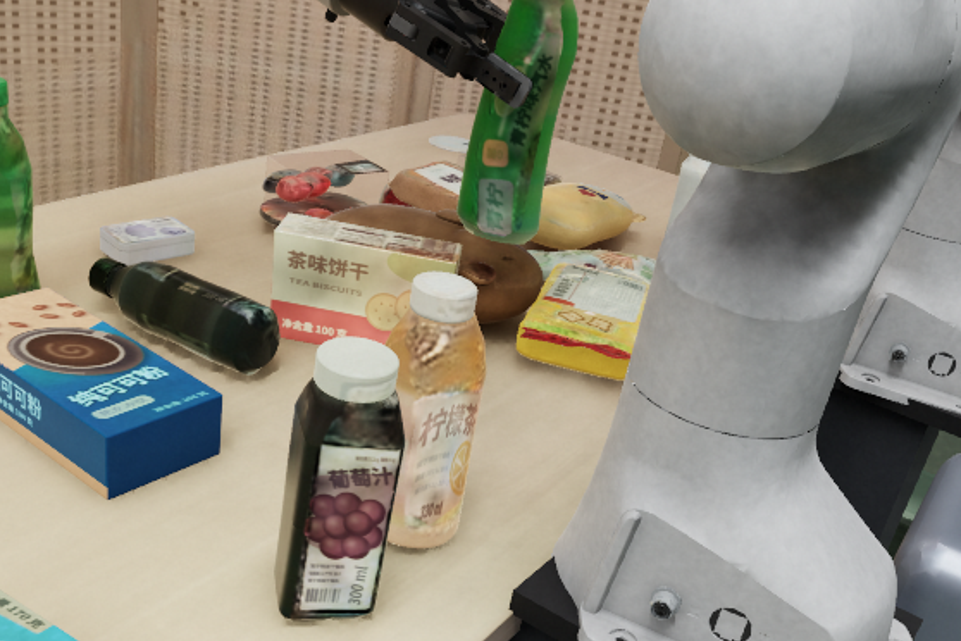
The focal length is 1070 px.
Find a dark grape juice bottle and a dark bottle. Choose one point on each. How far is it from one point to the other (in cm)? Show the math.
Dark grape juice bottle: pixel (345, 578), depth ≈ 59.9 cm
Dark bottle: pixel (204, 309), depth ≈ 83.4 cm
Difference in the image plane ≈ 21.8 cm
Depth difference = 83.4 - 59.9 = 23.5 cm
Distance = sqrt(difference in the image plane^2 + depth difference^2) = sqrt(21.8^2 + 23.5^2) = 32.1 cm
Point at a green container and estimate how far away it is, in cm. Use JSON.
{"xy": [550, 21], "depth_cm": 74.4}
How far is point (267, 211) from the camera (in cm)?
112.0
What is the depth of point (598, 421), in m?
0.874
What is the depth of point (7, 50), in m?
1.766
